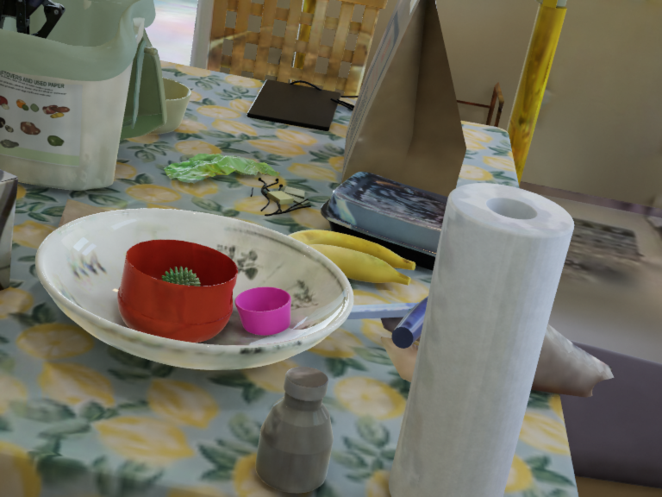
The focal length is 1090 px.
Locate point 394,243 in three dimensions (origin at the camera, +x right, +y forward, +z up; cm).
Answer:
(8.2, 142.2, 0.6)

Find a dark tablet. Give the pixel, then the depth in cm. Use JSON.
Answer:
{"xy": [274, 103], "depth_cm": 201.2}

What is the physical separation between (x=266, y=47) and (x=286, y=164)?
87.5 centimetres

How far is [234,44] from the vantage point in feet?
8.276

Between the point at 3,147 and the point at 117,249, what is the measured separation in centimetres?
30.3

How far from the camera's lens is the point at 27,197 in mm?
1432

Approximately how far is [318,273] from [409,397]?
1.090 ft

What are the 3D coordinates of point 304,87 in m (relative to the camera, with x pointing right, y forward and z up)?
(-0.052, 2.155, 0.317)

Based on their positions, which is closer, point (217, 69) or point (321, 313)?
point (321, 313)

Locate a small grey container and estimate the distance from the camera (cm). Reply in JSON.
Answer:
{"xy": [286, 447], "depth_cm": 91.7}

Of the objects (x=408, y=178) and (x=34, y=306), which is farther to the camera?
(x=408, y=178)

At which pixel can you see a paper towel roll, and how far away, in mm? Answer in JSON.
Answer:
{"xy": [488, 231], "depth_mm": 820}

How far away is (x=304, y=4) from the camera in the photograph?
3205 millimetres

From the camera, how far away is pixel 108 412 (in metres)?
1.003

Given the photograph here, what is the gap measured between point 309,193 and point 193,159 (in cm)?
19.1

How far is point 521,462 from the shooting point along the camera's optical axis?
3.429 feet

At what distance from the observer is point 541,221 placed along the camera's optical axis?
2.779 ft

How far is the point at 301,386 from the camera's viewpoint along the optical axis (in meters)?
0.908

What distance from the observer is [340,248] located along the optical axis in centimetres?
136.1

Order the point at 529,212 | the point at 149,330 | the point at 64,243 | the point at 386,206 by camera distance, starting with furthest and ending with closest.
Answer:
the point at 386,206 → the point at 64,243 → the point at 149,330 → the point at 529,212
